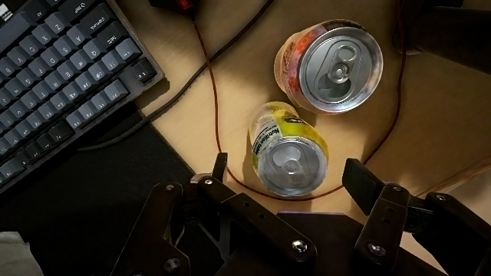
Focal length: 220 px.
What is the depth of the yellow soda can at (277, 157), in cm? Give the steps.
Actual size ≈ 5.9 cm
Endpoints: (258, 177), (310, 124)
Size in pixels = √((310 − 258)² + (177 − 124)²) = 74 px
Depth = focal length × actual size / size in pixels = 220 × 5.9 / 74 = 17.5 cm
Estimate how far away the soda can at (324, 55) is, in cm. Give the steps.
Actual size ≈ 6.2 cm
Endpoints: (312, 26), (347, 111)
Size in pixels = √((347 − 312)² + (111 − 26)²) = 92 px
Depth = focal length × actual size / size in pixels = 220 × 6.2 / 92 = 14.8 cm
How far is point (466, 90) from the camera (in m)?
0.268
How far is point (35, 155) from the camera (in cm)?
25.4
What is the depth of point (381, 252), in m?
0.071
